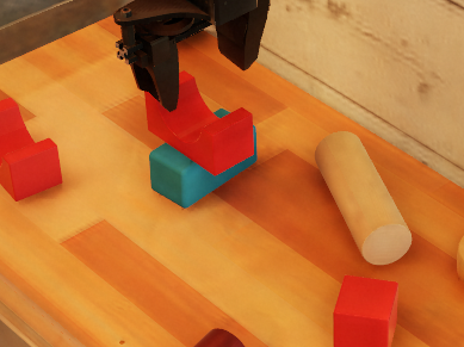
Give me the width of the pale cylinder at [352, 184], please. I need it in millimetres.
29 millimetres
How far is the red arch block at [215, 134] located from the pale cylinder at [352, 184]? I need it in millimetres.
81 millimetres
